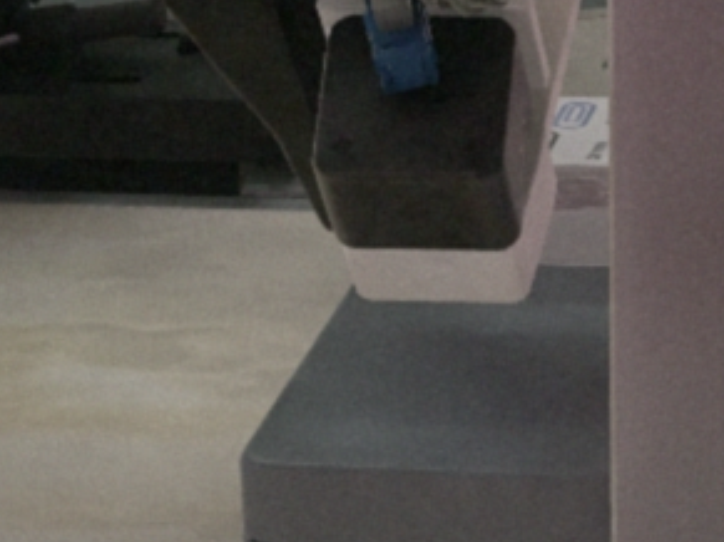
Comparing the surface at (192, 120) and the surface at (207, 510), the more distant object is the surface at (192, 120).
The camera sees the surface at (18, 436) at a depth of 40 inches.
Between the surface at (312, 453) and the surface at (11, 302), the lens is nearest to the surface at (312, 453).
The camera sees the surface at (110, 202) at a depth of 46 inches.
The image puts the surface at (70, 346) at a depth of 42 inches.
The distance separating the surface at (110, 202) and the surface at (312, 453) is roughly 11 inches.
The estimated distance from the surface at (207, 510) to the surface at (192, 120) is 8 inches.
